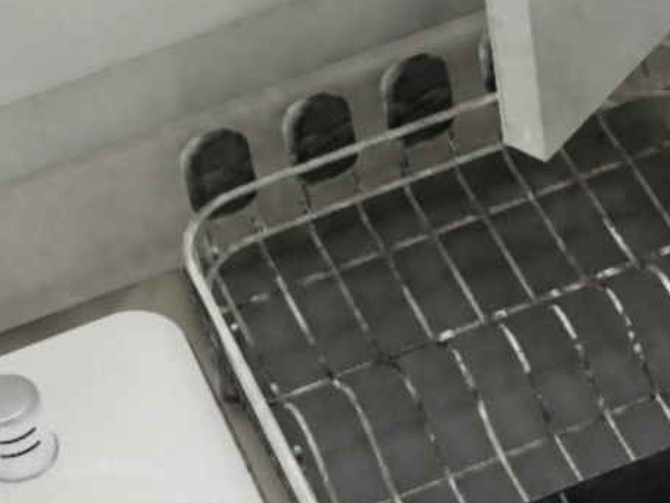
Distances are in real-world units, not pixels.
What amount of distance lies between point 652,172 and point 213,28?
0.278 m

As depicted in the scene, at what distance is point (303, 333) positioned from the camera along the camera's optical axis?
5.666ft

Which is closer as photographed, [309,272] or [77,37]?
[77,37]

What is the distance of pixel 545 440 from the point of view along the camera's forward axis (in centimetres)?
159.5

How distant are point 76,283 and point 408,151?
0.703 ft

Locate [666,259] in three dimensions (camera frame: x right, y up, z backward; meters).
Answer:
(0.190, -0.005, -1.725)

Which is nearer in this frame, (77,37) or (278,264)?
(77,37)

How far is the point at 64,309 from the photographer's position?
1.774m

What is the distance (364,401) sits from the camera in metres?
1.687

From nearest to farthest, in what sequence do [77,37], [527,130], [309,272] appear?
[527,130], [77,37], [309,272]

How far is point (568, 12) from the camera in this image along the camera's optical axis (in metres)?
1.063

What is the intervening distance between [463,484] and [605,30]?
0.586m

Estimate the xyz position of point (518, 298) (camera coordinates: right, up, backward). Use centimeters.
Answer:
(10.5, -2.7, -172.4)

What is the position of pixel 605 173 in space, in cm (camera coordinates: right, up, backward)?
(16.0, 4.6, -177.9)

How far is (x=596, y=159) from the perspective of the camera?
1.788m

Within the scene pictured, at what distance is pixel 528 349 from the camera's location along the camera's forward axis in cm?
169.7

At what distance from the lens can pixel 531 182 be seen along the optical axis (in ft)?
5.850

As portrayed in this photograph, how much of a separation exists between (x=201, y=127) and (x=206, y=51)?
0.163 ft

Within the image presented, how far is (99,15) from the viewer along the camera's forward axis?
1.641 metres

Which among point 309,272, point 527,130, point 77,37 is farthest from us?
point 309,272

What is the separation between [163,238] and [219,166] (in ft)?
0.401

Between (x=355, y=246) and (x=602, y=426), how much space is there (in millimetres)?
204

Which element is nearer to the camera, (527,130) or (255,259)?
(527,130)
